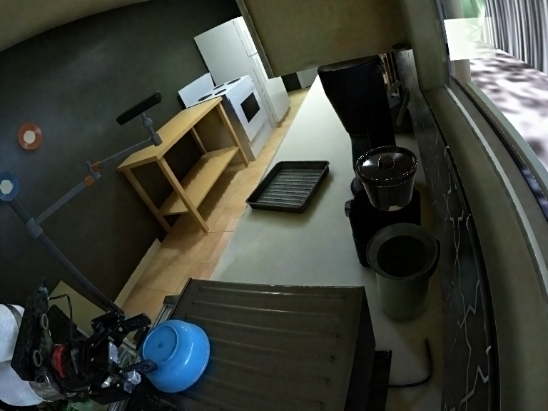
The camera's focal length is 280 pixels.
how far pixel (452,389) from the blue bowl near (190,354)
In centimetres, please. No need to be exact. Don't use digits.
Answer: Thirty-eight centimetres
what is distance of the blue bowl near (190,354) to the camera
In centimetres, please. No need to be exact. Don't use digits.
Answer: Thirty-two centimetres
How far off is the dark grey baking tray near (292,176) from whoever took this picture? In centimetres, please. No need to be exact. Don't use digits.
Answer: One hundred eleven centimetres
